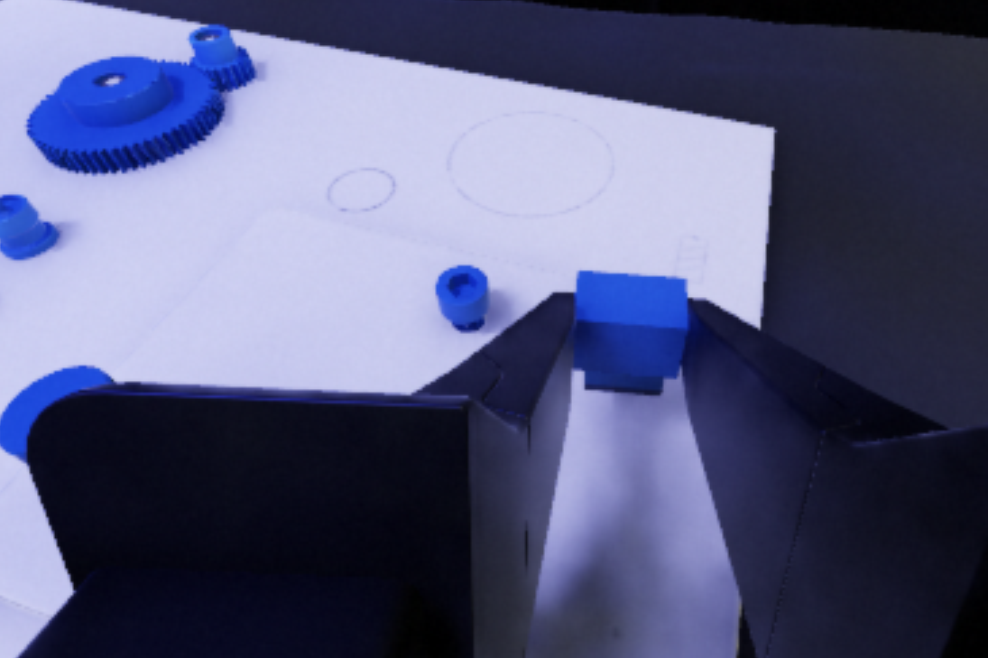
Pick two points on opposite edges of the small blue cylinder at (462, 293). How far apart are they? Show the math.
Actual size ≈ 1.8 cm
Edge pixels: (462, 265), (462, 333)
Size in pixels = 333 - 265 = 68 px
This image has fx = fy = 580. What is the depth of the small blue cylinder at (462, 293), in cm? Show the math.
Depth = focal length · actual size / size in pixels = 580 · 1.8 / 68 = 15.4 cm
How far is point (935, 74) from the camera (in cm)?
28.3
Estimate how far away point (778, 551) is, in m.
0.07
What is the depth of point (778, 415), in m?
0.07
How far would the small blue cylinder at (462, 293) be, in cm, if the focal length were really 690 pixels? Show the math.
Depth = focal length · actual size / size in pixels = 690 · 1.8 / 68 = 18.3 cm
